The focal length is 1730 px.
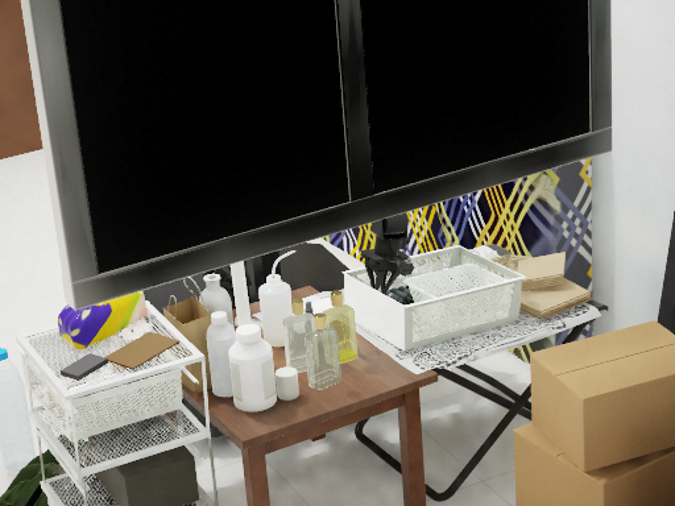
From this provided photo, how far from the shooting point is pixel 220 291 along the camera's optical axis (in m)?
3.986

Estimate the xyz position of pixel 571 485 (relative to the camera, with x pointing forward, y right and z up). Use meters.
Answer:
(3.745, 0.507, -0.504)

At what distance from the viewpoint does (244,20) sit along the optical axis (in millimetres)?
2795

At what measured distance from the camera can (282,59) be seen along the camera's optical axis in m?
2.855

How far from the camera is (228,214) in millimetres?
2899

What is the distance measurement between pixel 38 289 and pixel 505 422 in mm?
1892

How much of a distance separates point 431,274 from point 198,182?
1.418 metres

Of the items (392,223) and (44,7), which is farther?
(392,223)

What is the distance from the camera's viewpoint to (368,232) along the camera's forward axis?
17.605ft

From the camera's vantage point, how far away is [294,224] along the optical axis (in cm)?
296.8

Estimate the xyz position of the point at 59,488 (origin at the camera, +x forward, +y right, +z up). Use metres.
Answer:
(3.965, -0.637, -0.540)

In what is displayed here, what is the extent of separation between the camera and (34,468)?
4.229 metres

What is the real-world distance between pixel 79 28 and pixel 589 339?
1.630 m

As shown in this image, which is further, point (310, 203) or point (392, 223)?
point (392, 223)

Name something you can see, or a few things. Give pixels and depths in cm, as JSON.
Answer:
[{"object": "patterned cloth", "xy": [517, 331], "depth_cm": 407.1}, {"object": "white bottle", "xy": [251, 357], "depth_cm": 373.6}, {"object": "white mesh rack", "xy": [45, 366], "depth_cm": 369.8}, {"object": "white mesh tray", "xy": [369, 303], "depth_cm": 406.8}, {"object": "measuring cylinder", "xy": [240, 306], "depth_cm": 407.8}]

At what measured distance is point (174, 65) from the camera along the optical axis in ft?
9.048

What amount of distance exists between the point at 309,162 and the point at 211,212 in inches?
7.67

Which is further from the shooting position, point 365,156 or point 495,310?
point 495,310
